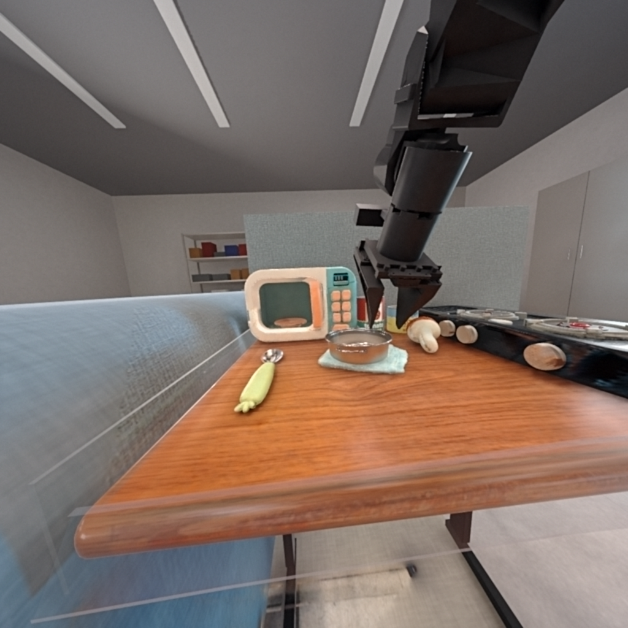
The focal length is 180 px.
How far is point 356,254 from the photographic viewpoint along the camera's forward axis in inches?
11.02

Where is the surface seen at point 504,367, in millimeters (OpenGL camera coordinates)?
(243, -68, -235)

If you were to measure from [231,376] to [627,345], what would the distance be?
426 millimetres

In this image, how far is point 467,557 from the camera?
0.515 meters

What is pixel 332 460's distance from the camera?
0.122 metres

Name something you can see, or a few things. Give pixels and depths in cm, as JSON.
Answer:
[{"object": "blue cloth", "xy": [394, 363], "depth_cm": 25.3}, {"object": "green-handled utensil", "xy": [257, 383], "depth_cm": 19.8}, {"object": "mushroom", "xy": [421, 335], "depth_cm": 31.7}, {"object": "silver pot", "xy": [368, 349], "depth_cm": 23.9}]

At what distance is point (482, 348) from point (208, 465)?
375 millimetres

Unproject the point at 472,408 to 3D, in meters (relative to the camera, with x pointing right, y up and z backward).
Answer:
(0.141, -0.084, -0.164)

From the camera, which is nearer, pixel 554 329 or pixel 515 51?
pixel 515 51

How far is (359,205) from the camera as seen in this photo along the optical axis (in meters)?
0.287

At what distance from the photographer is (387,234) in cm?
22.0

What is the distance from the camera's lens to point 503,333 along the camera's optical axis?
0.256 meters

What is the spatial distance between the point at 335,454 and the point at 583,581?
0.976 m

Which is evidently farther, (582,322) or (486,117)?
(582,322)

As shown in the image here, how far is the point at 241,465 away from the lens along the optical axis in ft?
0.402

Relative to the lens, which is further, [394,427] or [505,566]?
[505,566]

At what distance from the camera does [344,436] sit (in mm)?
141

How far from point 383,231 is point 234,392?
0.261m
